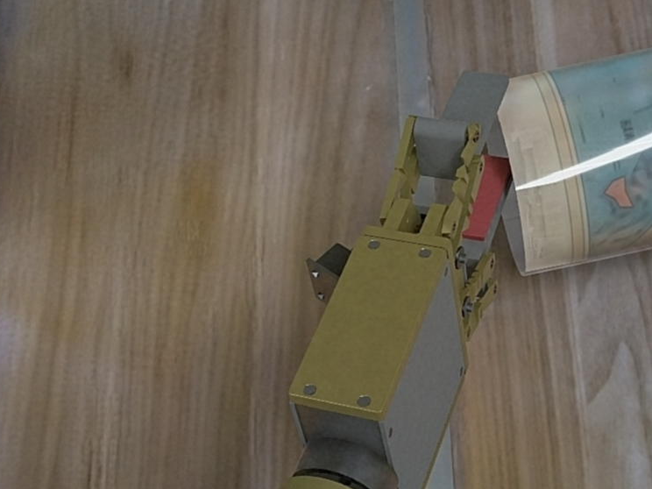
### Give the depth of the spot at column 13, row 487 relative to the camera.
74.7cm.

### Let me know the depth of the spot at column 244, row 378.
75.8cm.

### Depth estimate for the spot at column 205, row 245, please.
79.3cm.

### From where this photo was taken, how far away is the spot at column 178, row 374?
76.3cm.

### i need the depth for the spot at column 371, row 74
82.7cm.

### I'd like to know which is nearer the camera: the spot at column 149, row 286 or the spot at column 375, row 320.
The spot at column 375, row 320.

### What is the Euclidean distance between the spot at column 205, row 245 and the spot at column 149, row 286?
3.9cm.

